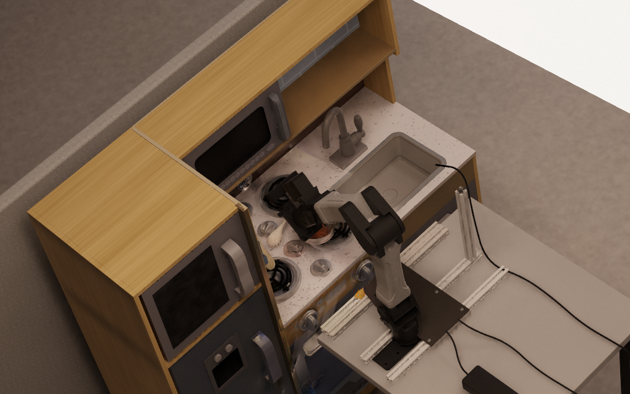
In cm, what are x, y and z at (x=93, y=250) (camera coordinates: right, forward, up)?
(-48.0, 371.9, -11.7)

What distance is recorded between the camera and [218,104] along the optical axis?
12.916 feet

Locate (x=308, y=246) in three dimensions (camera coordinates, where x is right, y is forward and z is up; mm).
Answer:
(-16, 4209, -122)

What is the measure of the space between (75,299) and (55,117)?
5.170 ft

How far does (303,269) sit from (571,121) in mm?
1311

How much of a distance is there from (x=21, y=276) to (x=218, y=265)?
545 millimetres

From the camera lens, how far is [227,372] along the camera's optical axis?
159.75 inches

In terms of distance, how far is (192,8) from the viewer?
5.706m

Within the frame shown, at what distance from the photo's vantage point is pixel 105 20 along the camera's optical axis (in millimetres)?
5740

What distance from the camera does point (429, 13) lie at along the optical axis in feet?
18.088

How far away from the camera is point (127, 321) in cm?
378.4

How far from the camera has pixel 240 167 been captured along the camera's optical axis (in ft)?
13.252

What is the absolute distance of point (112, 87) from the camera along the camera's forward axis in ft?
18.147

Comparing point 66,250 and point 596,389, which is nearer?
point 66,250

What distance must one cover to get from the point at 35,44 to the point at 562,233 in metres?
1.942

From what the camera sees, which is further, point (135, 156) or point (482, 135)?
point (482, 135)

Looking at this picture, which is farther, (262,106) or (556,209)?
(556,209)
